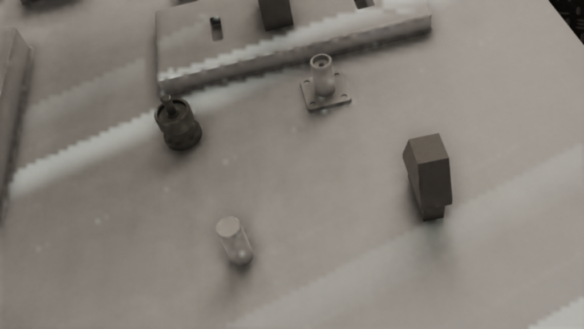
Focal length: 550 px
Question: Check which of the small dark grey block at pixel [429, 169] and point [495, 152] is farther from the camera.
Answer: Point [495, 152].

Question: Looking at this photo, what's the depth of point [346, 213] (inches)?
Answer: Approximately 7 inches.

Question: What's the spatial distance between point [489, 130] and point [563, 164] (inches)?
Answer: Approximately 1 inch.

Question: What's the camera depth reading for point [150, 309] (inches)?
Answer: Approximately 7 inches.

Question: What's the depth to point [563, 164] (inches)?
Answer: Approximately 7 inches.

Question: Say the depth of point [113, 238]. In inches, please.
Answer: Approximately 8 inches.

